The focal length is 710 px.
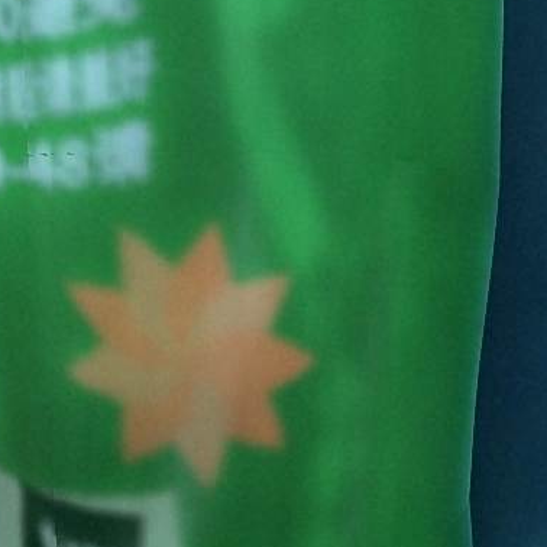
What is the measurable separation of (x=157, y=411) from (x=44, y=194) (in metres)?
0.022

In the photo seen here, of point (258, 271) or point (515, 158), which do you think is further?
point (515, 158)

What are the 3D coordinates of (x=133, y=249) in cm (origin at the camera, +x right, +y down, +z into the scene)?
(-1.2, -0.2, 6.2)

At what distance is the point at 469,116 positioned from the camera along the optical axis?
2.80 inches

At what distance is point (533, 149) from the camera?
0.388 ft

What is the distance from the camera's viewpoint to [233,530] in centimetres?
6.4

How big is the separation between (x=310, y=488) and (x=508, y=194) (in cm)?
7.3

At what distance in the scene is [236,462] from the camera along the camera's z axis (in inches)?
2.50

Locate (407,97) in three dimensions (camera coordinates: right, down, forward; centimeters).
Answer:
(1.2, -1.6, 6.5)

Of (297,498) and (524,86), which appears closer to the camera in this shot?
(297,498)

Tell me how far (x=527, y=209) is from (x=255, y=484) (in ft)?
0.252

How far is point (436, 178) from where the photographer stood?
2.67 inches

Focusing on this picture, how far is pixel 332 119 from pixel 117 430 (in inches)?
1.33

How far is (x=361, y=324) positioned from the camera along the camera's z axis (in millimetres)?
65

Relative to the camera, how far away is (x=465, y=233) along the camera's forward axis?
0.072m

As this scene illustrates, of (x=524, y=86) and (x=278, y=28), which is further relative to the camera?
(x=524, y=86)

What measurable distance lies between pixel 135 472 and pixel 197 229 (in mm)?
23

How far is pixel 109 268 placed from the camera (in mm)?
63

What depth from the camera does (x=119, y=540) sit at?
6.5 cm

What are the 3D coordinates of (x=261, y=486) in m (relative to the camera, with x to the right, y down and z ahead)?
(-0.001, 0.020, 0.064)

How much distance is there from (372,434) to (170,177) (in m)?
0.031
